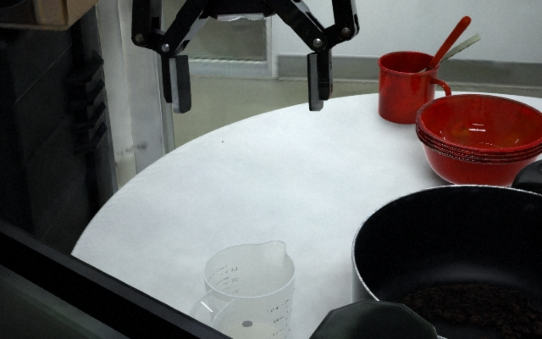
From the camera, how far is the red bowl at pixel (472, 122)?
1089 mm
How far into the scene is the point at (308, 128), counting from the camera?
1170 mm
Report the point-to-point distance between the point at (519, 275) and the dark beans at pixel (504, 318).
64 mm
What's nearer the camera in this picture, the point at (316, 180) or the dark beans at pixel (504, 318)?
The dark beans at pixel (504, 318)
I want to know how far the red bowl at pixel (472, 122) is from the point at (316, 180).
225 mm
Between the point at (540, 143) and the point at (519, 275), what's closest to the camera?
The point at (519, 275)
